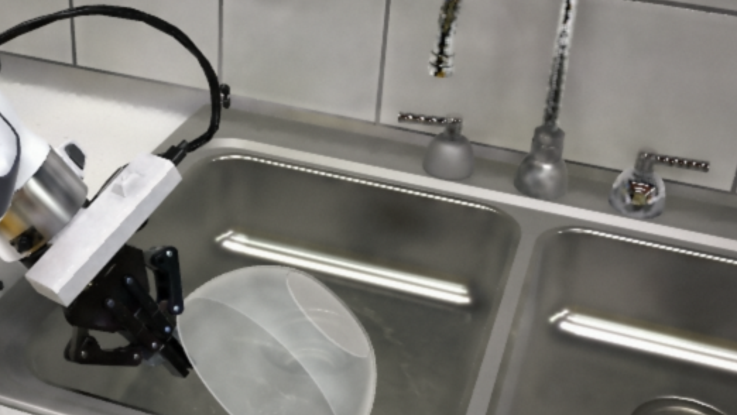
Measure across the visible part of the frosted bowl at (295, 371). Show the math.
Actual span ≈ 16.7 cm
Edges: (183, 348), (372, 348)
Span in the image = 372 - 183 = 189 px
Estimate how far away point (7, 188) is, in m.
0.718
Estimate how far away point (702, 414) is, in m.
1.038
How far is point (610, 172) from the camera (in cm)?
118.7
